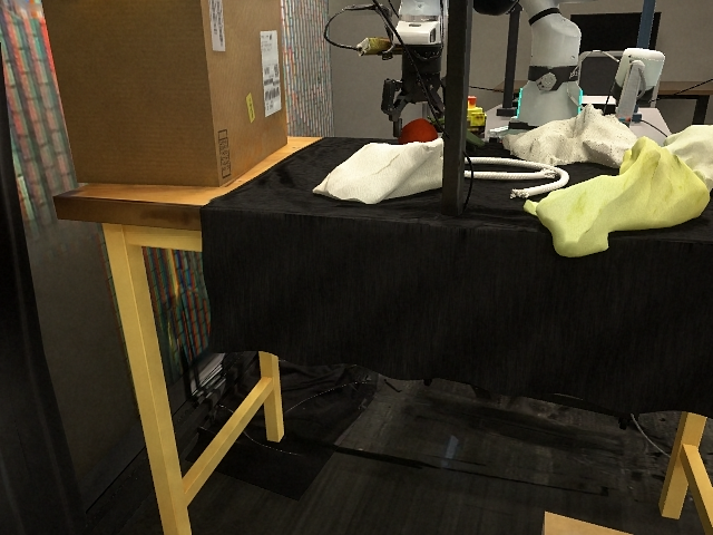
The z-distance from the camera to the white rope at (549, 171) is 92.0 cm.
For the yellow-green cloth at (643, 175) versus the headset at (624, 88), closer to the camera is the yellow-green cloth.
The camera's distance to the point at (575, 1) comes out to 129.9 cm.
In camera coordinates, the point at (55, 217) has a depth of 117.8 cm.
In camera coordinates, the white cloth at (389, 176) has a depth of 80.8 cm.
Measured point to point, the headset at (624, 88) and the white cloth at (389, 176) are 72.2 cm apart.
The camera sees the white towel at (536, 144) at a depth of 102.7 cm.
Measured in 3D, the distance from the yellow-green cloth at (643, 175) to the point at (289, 305) is 48.8 cm.
